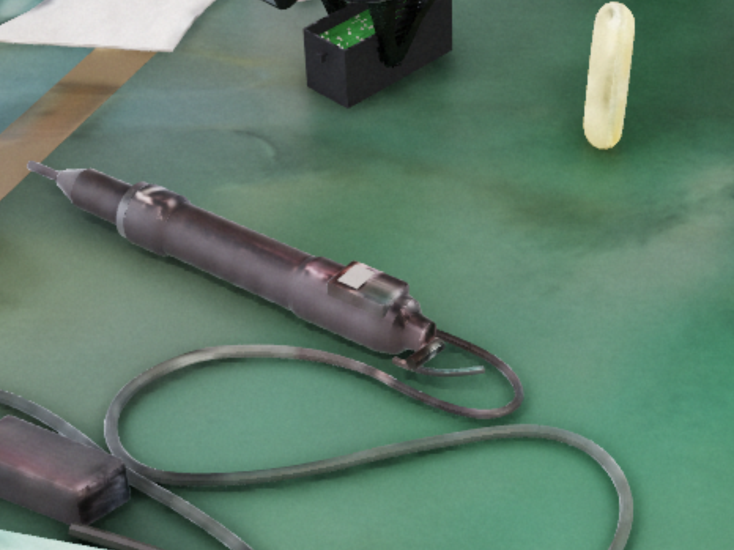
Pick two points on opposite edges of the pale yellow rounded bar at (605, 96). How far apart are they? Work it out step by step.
True size ≈ 9.5 cm
Edge pixels: (600, 148), (616, 3)
Apparent size = √((616 − 600)² + (148 − 3)²) = 146 px
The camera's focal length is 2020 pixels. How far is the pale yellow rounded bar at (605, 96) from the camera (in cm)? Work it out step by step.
Distance = focal length × true size ÷ apparent size = 2020 × 9.5 ÷ 146 = 131.4 cm
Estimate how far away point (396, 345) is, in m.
1.125
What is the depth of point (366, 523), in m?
1.039
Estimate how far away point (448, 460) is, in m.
1.079
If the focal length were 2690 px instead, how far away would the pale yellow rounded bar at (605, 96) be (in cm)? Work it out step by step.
Distance = focal length × true size ÷ apparent size = 2690 × 9.5 ÷ 146 = 175.0 cm
